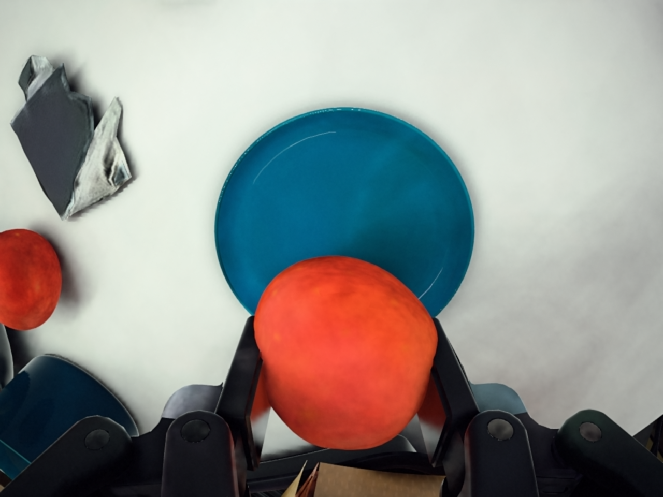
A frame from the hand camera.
- the reddish-orange toy at [339, 313] depth (from camera): 7 centimeters
- point [264, 424] camera depth: 7 centimeters
- point [631, 175] depth (from camera): 12 centimeters
- z offset point [389, 69] from point [279, 323]: 4 centimeters
